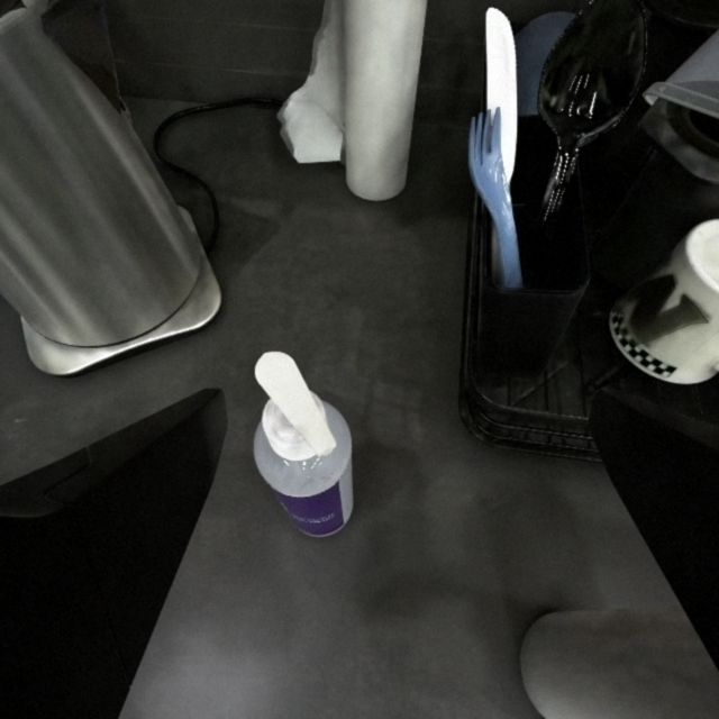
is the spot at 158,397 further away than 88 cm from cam No.
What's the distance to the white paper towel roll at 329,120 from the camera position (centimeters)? The camera is 45.6 cm from the white paper towel roll at 329,120.
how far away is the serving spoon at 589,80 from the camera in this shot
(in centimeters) About 28.6 cm from the camera.
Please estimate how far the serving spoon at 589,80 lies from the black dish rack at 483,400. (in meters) It comes to 0.208 m.
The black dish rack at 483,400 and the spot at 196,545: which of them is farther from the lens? That would be the spot at 196,545.
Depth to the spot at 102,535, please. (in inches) Roughly 2.6 in from the viewpoint.
